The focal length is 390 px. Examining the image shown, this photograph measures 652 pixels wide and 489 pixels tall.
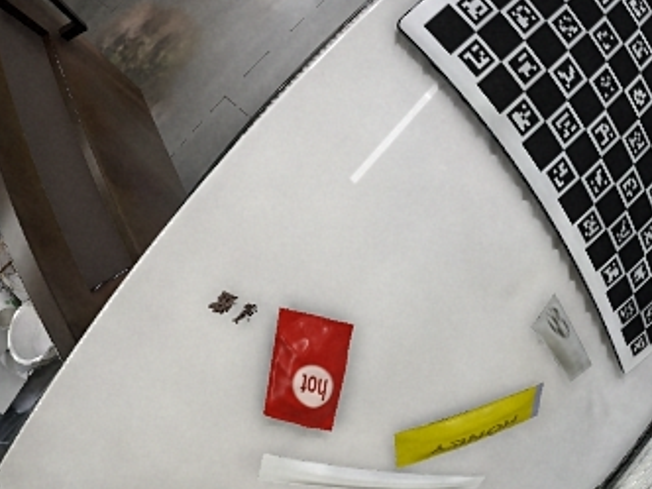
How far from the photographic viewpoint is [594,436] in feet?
0.811

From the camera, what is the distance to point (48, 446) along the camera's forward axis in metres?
0.173

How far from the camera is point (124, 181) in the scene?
1.497 ft

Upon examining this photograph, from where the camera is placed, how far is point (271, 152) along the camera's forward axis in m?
0.178

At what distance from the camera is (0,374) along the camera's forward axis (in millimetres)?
545

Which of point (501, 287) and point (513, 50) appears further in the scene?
point (501, 287)

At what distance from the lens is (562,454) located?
24.2 centimetres

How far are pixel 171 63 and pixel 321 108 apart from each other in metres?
0.971

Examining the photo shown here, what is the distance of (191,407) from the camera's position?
186mm

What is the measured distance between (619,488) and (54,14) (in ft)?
2.859

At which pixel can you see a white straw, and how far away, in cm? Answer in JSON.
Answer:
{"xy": [281, 470], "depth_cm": 19.7}

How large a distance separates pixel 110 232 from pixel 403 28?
349 millimetres

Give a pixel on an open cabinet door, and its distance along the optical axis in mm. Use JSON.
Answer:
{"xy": [14, 93], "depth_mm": 248}

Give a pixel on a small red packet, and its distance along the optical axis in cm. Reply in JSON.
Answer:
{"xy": [289, 395], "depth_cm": 18.0}

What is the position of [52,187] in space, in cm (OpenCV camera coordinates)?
(-23.4, -5.4, 27.3)

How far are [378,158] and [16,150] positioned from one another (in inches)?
9.99

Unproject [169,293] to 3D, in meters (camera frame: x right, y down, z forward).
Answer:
(-0.076, 0.024, 0.177)

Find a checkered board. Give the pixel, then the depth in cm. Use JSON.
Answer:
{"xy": [651, 222], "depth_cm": 19.6}

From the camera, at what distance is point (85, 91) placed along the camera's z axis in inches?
16.58

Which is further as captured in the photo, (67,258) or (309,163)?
(67,258)
